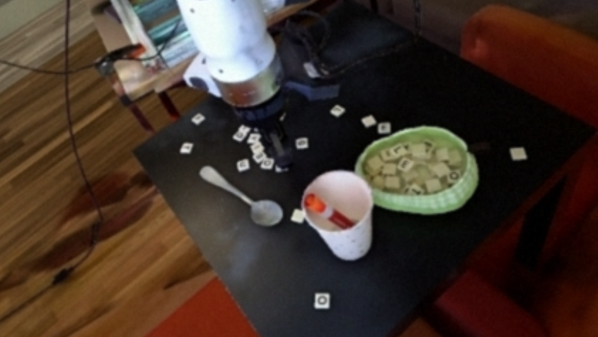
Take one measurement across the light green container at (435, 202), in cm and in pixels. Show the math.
Physical size ≈ 16.0 cm
Edges: (363, 152), (475, 187)
Size in the image = √((475 - 363)² + (187 - 152)²) = 117 px
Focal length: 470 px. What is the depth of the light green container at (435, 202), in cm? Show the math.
Depth = focal length × physical size / size in the image = 470 × 16.0 / 117 = 64.3 cm
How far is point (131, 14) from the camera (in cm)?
112.2
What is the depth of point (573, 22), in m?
1.47
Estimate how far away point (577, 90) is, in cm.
114.3
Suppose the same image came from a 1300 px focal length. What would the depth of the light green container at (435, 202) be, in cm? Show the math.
Depth = focal length × physical size / size in the image = 1300 × 16.0 / 117 = 177.8 cm
